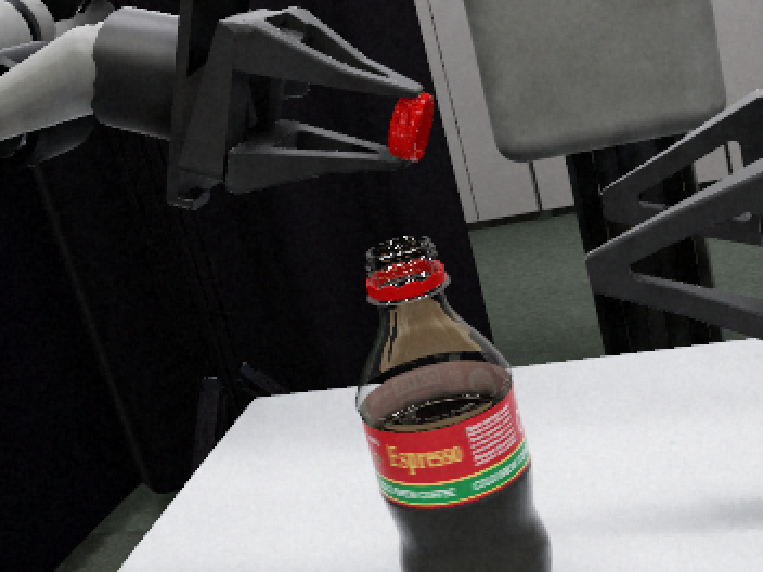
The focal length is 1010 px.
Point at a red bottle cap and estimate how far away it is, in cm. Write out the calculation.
Position in the image: (406, 115)
Endpoints: (402, 157), (417, 97)
Apparent size = √((417 − 402)² + (157 − 97)²) = 62 px
True size ≈ 2.6 cm
Depth = focal length × true size ÷ apparent size = 1010 × 2.6 ÷ 62 = 42.4 cm
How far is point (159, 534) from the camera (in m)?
0.556
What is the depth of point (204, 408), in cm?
178.8
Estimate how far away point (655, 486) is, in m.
0.472
